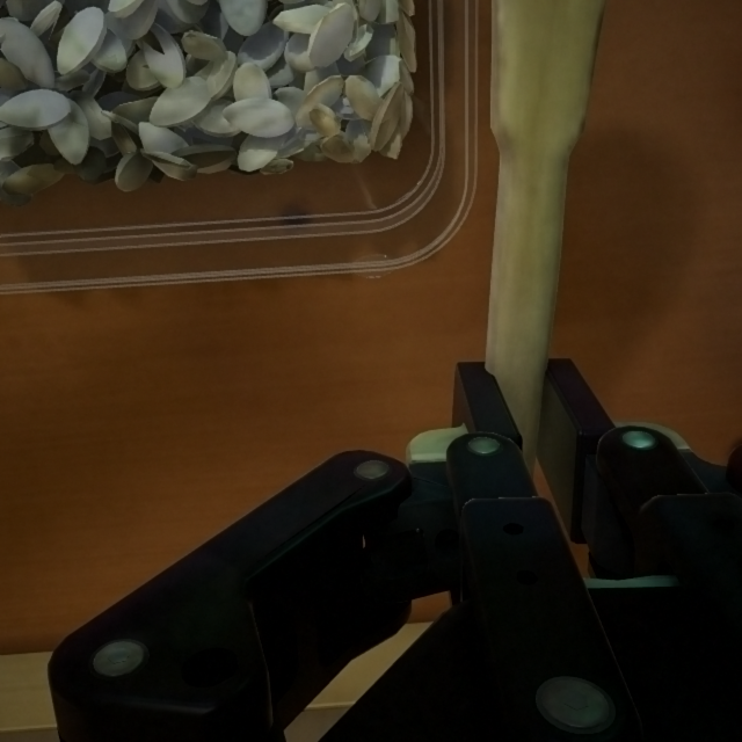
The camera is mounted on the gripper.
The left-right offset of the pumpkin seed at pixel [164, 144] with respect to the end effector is 8.3 centimeters to the left.
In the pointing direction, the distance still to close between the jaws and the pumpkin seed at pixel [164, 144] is 7.2 centimeters.
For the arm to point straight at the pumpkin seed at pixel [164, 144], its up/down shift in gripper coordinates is 4.3 centimeters up.
